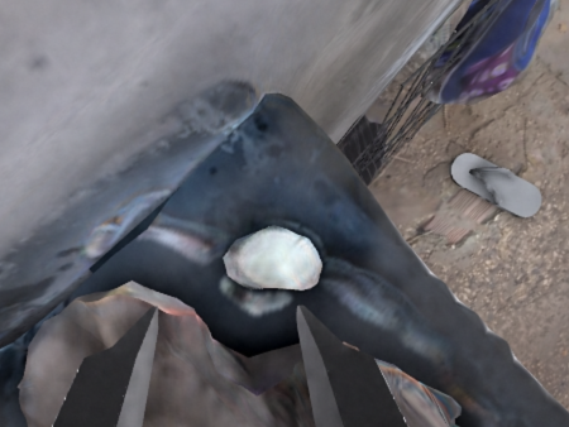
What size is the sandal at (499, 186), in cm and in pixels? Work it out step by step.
True span ≈ 24.5 cm
Edges: (452, 160), (539, 208)
Span in pixels = √((539 − 452)² + (208 − 160)²) = 99 px
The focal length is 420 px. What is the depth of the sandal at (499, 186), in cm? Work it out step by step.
Distance = focal length × true span ÷ span in pixels = 420 × 24.5 ÷ 99 = 103.9 cm
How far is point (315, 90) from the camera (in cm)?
23.8
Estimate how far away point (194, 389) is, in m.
0.120
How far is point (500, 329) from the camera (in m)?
1.030
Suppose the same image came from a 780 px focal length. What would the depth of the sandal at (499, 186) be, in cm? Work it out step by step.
Distance = focal length × true span ÷ span in pixels = 780 × 24.5 ÷ 99 = 193.0 cm
